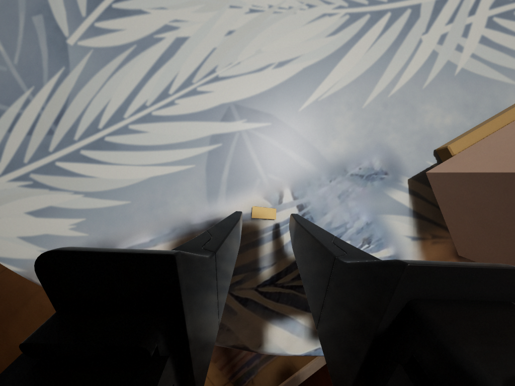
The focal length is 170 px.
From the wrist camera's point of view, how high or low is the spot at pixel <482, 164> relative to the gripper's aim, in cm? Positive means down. -3.4
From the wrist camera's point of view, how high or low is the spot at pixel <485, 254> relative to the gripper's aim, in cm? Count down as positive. 3.1
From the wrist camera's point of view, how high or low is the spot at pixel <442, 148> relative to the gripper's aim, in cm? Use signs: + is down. -4.1
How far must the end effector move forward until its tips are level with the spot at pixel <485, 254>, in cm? 0.5
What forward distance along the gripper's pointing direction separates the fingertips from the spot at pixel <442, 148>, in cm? 4.9
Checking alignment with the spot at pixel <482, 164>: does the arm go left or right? right
